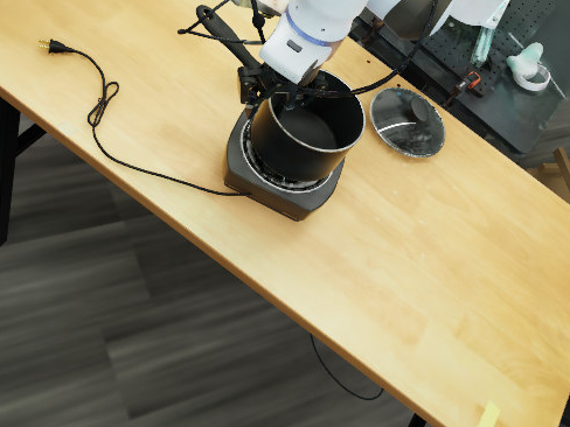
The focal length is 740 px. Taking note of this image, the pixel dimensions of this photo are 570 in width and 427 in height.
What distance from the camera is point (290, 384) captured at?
1.917 m

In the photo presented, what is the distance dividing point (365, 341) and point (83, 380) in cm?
82.9

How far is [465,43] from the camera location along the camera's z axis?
163.2cm

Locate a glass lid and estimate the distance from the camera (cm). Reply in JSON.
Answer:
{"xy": [417, 119], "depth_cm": 141.7}

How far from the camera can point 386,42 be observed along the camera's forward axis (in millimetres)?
1573

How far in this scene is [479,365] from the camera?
1252 mm

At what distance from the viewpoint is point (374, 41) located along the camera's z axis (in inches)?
63.86

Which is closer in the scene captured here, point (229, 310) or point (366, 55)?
point (366, 55)

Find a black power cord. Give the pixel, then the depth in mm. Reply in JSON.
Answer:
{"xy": [54, 46], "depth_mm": 1236}

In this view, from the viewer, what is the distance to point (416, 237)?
133.6cm

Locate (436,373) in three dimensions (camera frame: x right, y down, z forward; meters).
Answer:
(0.247, 0.262, 1.215)

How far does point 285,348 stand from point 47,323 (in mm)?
603

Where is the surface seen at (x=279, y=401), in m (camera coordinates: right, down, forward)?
(-0.013, 0.476, 1.885)

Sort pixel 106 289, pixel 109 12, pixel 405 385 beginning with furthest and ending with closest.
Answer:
1. pixel 106 289
2. pixel 109 12
3. pixel 405 385

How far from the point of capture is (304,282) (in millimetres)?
1209

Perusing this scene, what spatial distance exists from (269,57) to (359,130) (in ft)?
0.965

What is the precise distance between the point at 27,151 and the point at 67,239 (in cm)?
27.8

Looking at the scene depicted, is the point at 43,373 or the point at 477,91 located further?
the point at 43,373

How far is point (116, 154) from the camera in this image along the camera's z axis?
47.23 inches
